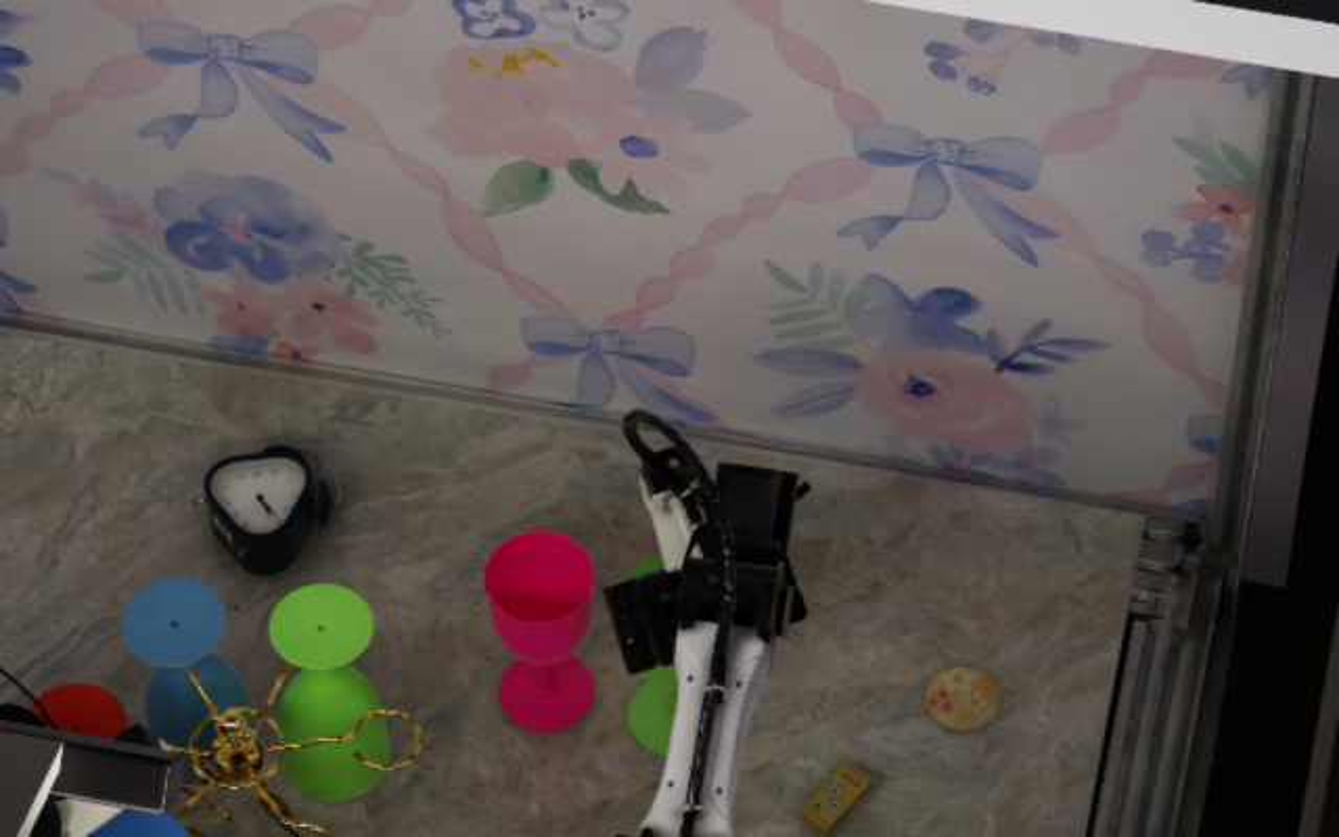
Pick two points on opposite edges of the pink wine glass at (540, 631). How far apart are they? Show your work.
True size ≈ 6.7 cm
Edge pixels: (496, 631), (585, 631)
Size in the image = 585 - 496 = 89 px
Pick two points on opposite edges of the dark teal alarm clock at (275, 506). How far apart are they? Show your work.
True size ≈ 9.0 cm
Edge pixels: (227, 458), (307, 538)
Size in the image = √((307 - 227)² + (538 - 458)²) = 113 px
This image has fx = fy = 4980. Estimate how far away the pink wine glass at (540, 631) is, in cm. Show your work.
Depth = focal length × true size / size in the image = 4980 × 6.7 / 89 = 374.9 cm
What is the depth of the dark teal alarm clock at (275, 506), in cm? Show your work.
Depth = focal length × true size / size in the image = 4980 × 9.0 / 113 = 396.6 cm
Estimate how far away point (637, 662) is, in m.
3.60
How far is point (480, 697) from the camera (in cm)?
388.6
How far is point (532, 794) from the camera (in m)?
3.84
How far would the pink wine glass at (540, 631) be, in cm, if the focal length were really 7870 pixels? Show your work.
Depth = focal length × true size / size in the image = 7870 × 6.7 / 89 = 592.5 cm
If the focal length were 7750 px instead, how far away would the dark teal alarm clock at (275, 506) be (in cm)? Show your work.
Depth = focal length × true size / size in the image = 7750 × 9.0 / 113 = 617.3 cm
